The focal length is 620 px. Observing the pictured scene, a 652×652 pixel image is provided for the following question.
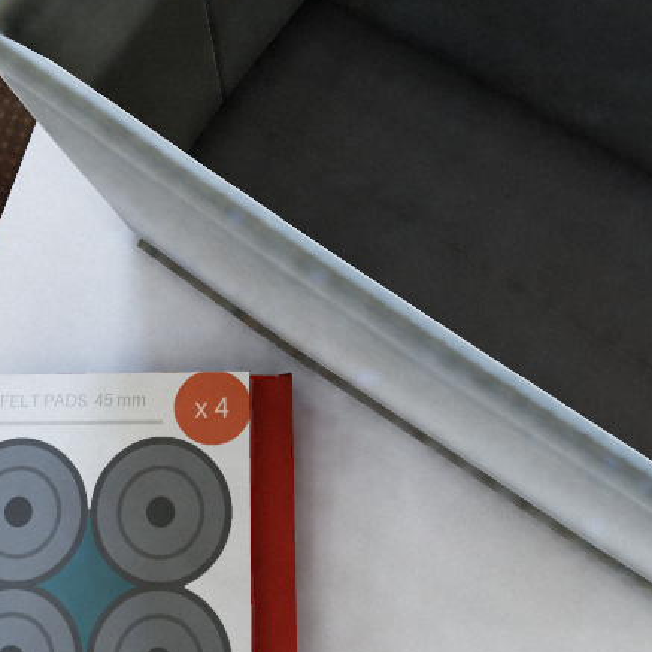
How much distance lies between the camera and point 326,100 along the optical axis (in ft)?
0.875

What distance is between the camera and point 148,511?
202 millimetres

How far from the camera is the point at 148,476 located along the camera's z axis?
0.667ft

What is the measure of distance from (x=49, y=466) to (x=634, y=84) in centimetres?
24.4

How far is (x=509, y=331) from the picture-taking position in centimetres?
25.4

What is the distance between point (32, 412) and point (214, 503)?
0.233 ft

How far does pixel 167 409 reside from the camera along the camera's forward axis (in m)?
0.207

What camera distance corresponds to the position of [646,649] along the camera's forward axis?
0.793 ft

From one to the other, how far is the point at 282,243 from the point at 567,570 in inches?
7.48

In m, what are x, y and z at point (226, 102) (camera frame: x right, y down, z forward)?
(-0.044, -0.097, 0.264)

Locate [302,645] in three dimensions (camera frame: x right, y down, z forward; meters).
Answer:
(-0.010, 0.121, 0.234)

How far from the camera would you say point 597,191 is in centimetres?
26.5

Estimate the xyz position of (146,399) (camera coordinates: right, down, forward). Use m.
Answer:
(-0.063, 0.025, 0.208)

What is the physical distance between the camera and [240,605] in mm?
199

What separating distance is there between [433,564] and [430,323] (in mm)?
151

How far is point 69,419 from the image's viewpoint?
20.5 centimetres
